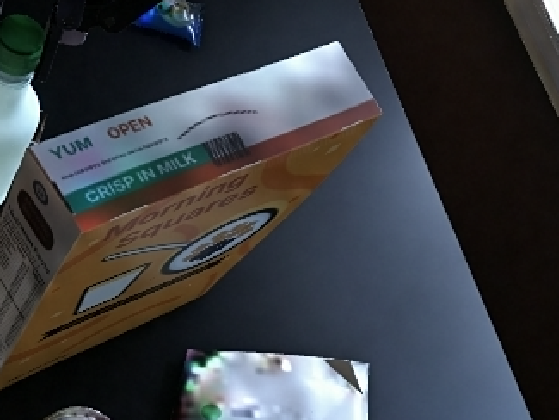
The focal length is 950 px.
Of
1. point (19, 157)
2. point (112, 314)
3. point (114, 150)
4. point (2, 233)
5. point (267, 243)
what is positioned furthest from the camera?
point (267, 243)

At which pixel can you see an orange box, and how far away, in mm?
(270, 138), 488 mm

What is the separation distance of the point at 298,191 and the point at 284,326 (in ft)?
0.749

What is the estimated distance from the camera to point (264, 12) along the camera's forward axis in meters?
0.921

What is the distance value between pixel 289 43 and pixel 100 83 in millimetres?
202

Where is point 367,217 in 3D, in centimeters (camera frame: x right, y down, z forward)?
(7.8, 0.7, 86.3)

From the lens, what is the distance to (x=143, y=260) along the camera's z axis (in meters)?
0.534

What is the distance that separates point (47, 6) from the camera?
82.1 cm

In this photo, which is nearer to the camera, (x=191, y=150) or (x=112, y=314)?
(x=191, y=150)

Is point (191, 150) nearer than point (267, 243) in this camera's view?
Yes

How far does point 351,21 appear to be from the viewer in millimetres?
964

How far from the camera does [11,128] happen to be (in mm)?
496

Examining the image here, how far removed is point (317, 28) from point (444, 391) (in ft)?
1.206

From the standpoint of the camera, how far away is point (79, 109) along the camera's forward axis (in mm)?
788

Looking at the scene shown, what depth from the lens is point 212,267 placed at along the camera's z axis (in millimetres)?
661

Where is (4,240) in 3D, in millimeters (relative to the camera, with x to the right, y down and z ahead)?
(-146, 16, 496)

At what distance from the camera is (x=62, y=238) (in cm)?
43.5

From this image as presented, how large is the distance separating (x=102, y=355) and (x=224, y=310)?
4.34 inches
